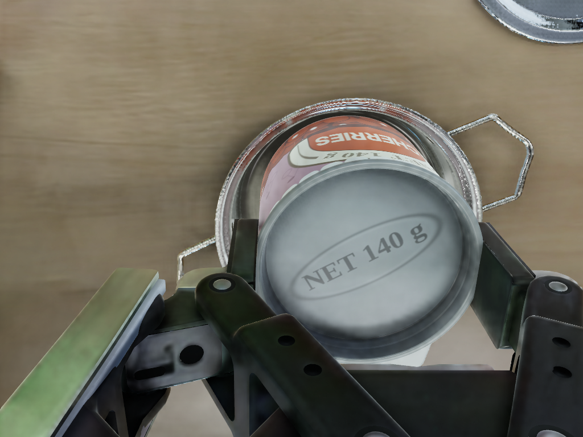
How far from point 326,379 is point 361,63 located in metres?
0.15

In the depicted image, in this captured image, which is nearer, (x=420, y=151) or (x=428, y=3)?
(x=428, y=3)

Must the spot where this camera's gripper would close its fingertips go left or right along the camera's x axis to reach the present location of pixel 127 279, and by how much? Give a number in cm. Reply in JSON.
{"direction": "left", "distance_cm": 5.6}

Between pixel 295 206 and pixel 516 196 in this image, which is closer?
pixel 295 206

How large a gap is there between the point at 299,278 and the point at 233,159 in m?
0.08

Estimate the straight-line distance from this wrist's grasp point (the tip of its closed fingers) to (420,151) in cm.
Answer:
6.6

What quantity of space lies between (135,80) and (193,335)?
0.13m

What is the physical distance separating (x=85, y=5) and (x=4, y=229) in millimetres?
100

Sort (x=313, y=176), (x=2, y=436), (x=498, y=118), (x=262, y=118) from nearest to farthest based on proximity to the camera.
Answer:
(x=2, y=436), (x=313, y=176), (x=498, y=118), (x=262, y=118)

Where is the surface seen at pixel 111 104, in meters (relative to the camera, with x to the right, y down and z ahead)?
(-0.070, -0.044, 0.213)

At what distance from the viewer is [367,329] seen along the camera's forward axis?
0.566 ft

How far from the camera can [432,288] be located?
6.59 inches

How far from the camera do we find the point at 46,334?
0.824ft

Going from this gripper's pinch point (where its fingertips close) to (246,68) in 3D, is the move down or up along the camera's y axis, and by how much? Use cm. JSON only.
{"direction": "up", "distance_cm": 6.4}

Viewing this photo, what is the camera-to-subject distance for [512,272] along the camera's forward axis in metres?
0.14

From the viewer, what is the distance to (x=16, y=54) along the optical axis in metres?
0.20

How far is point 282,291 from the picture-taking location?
166mm

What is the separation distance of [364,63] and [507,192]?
0.08 meters

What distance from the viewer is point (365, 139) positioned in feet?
0.54

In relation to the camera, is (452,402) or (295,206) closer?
(452,402)

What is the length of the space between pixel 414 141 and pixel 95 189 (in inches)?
5.21

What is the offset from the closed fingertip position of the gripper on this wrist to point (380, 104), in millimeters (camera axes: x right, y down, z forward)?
(9, -45, 10)

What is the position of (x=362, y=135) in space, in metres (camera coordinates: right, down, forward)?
(0.022, -0.026, 0.168)

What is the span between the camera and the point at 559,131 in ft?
0.73

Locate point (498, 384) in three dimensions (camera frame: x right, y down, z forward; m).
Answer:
(0.037, 0.030, 0.098)

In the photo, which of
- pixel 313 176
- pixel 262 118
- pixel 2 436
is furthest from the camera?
pixel 262 118

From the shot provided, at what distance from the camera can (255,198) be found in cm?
22.8
